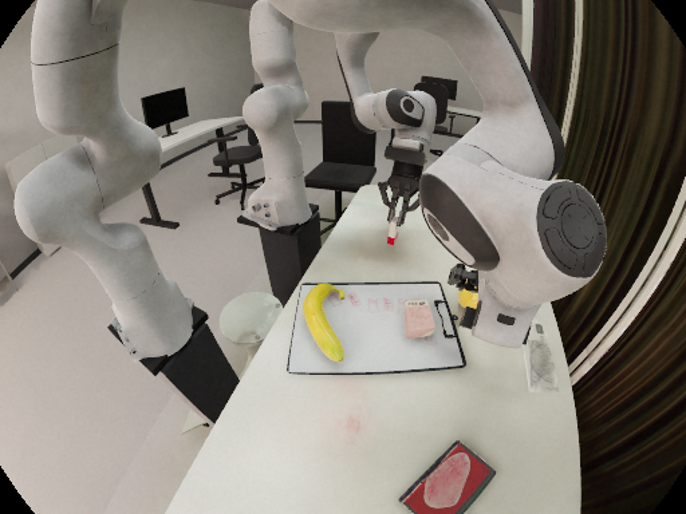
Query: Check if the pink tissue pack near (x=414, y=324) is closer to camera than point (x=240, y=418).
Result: No
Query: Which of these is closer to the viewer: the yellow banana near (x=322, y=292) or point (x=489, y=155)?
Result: Point (x=489, y=155)
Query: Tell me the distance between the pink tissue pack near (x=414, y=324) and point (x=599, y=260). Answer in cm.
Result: 35.6 cm
